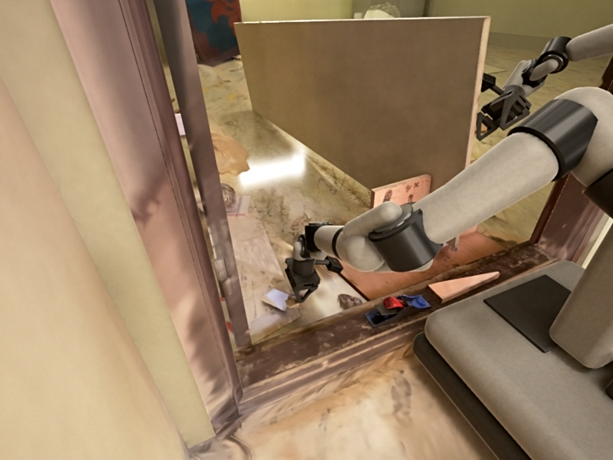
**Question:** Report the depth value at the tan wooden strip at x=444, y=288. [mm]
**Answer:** Estimated at 922 mm.

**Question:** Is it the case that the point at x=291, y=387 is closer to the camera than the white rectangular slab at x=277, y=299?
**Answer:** Yes.

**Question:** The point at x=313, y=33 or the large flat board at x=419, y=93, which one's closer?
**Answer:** The large flat board at x=419, y=93 is the nearer one.

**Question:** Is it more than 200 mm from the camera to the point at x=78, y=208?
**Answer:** Yes.

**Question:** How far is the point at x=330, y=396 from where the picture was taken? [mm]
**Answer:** Somewhere near 791 mm.

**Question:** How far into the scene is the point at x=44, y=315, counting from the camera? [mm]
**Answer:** 258 mm.

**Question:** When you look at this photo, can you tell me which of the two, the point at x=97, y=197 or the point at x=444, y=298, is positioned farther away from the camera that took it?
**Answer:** The point at x=444, y=298 sits farther back.

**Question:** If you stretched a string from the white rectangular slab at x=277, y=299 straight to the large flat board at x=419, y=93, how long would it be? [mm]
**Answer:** About 711 mm.

